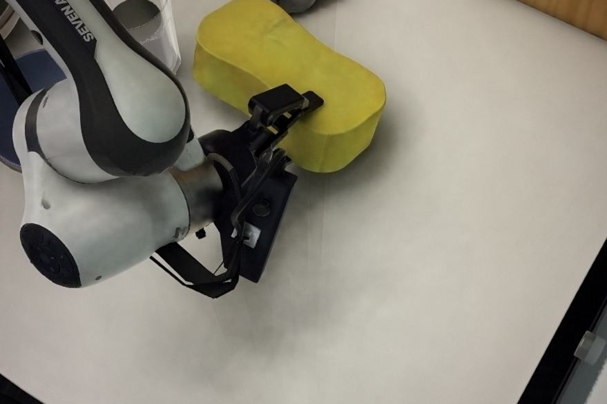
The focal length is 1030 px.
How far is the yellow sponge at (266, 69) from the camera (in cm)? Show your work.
Physical size: about 23.2 cm
Opposite edges: (200, 23), (370, 143)
Size in pixels = sqrt((370 - 200)^2 + (143 - 23)^2) = 208 px
Distance from the camera = focal length * physical size / size in pixels = 1030 * 23.2 / 208 = 114.9 cm
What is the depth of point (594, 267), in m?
1.876
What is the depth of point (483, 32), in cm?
124.5
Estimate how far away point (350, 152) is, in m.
1.127
